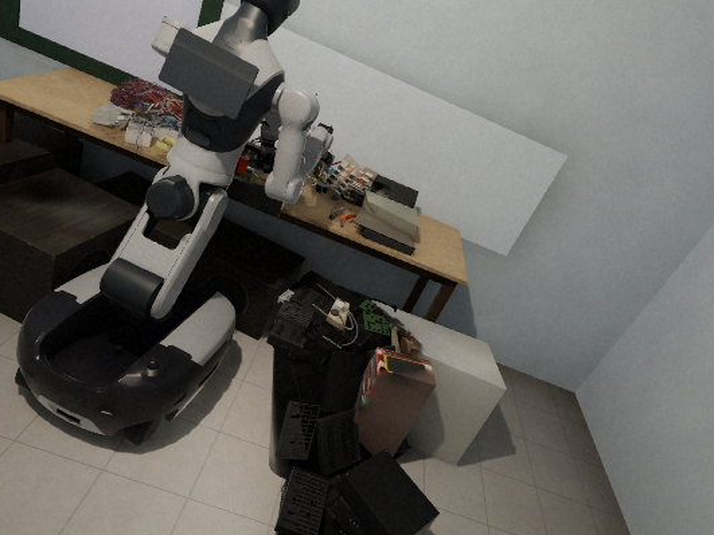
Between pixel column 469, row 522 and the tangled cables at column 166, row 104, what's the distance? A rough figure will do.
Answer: 2.3 m
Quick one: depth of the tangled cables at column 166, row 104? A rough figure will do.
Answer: 2.4 m
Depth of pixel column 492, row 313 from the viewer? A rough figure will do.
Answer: 3.0 m
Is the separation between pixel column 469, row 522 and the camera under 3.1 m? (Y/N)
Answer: Y
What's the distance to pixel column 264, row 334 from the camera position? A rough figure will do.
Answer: 2.6 m
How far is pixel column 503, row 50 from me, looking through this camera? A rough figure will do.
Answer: 2.3 m
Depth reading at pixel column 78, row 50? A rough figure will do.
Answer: 2.5 m
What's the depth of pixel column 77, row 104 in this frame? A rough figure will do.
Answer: 2.3 m
